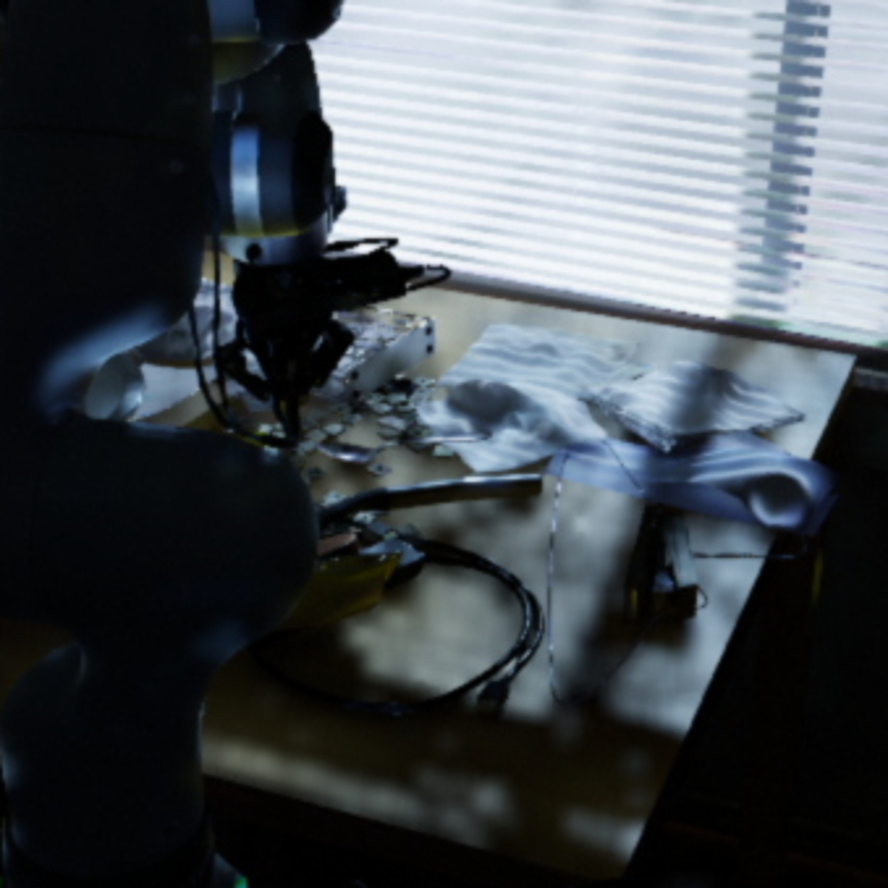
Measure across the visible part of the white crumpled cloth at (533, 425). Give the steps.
Physical size: about 17.3 cm
Edges: (426, 425), (597, 425)
Size in pixels = 597 - 426 = 171 px
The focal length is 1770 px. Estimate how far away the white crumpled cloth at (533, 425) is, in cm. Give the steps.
Depth = focal length * physical size / size in pixels = 1770 * 17.3 / 171 = 179.1 cm
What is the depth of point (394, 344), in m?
1.876
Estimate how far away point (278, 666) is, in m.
1.460
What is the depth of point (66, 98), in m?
0.845
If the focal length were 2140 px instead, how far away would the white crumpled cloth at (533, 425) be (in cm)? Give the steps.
Depth = focal length * physical size / size in pixels = 2140 * 17.3 / 171 = 216.5 cm
